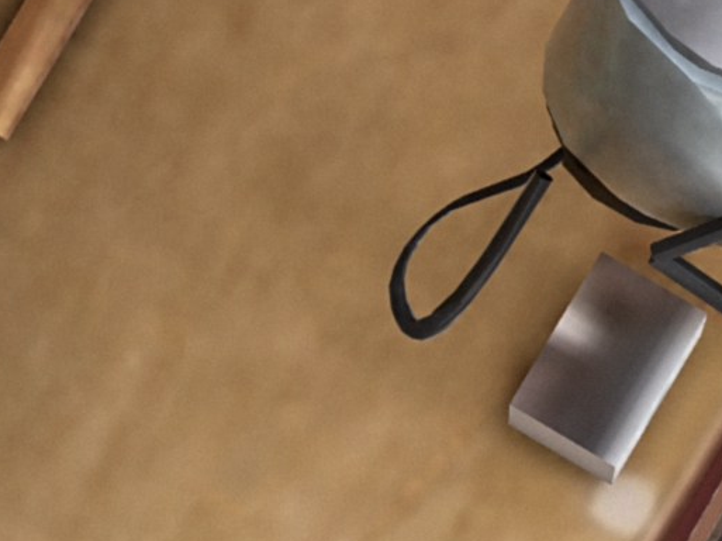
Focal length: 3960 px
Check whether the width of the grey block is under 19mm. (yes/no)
No.
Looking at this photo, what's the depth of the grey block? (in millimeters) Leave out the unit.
1125
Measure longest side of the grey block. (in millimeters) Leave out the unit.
59
